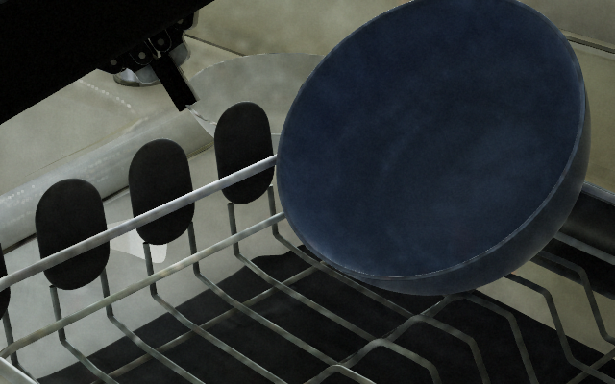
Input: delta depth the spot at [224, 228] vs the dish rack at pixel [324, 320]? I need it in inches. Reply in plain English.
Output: Behind the dish rack at pixel [324, 320], at a greater camera distance, sits the spot at [224, 228], by 5.0in.
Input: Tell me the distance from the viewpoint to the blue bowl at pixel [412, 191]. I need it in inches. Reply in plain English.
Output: From the viewpoint of this photo, the blue bowl at pixel [412, 191] is 30.4in away.
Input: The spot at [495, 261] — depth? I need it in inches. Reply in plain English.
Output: In this image, the depth of the spot at [495, 261] is roughly 26.3in.
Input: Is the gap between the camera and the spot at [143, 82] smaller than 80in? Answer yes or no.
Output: yes
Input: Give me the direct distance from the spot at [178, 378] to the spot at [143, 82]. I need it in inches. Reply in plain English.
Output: The distance separating the spot at [178, 378] and the spot at [143, 82] is roughly 9.2in.
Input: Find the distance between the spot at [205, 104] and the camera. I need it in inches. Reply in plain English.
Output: The spot at [205, 104] is at a depth of 36.8in.
